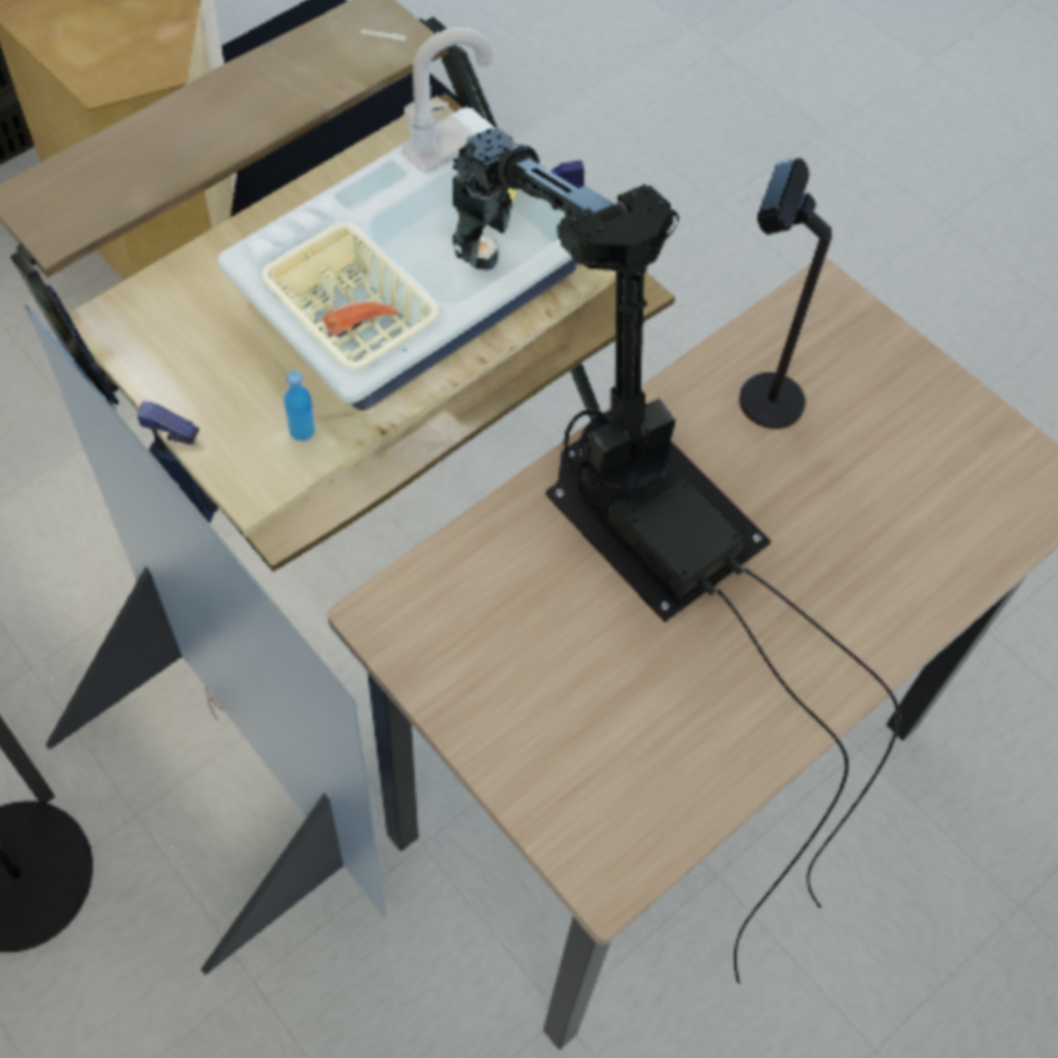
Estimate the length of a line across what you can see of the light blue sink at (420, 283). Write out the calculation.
Physical size ≈ 25.5 cm
Opposite edges: (349, 176), (462, 346)
Size in the image = √((462 - 349)² + (346 - 176)²) = 204 px
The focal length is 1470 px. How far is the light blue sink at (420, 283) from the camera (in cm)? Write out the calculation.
Distance from the camera = focal length × physical size / size in the image = 1470 × 25.5 / 204 = 183.8 cm
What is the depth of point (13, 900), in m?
2.118
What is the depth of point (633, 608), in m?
1.578
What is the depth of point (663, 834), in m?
1.445
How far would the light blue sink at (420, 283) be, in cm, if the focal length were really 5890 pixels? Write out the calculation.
Distance from the camera = focal length × physical size / size in the image = 5890 × 25.5 / 204 = 736.2 cm
